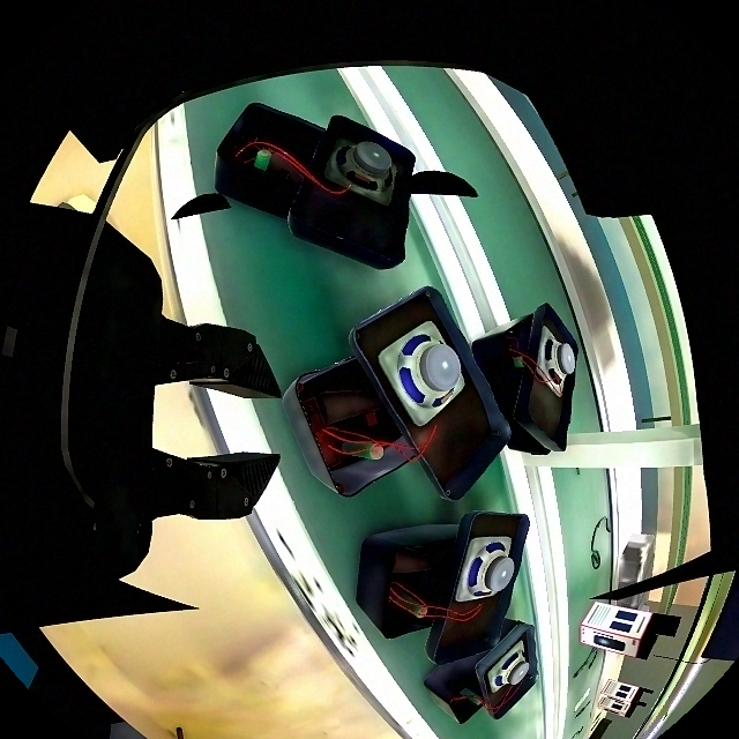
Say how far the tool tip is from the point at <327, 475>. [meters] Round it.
roughly 0.15 meters

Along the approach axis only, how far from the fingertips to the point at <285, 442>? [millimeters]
188 millimeters.

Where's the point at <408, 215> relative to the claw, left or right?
I'd say right.

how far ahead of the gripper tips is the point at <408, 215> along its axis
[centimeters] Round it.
15 centimeters ahead.

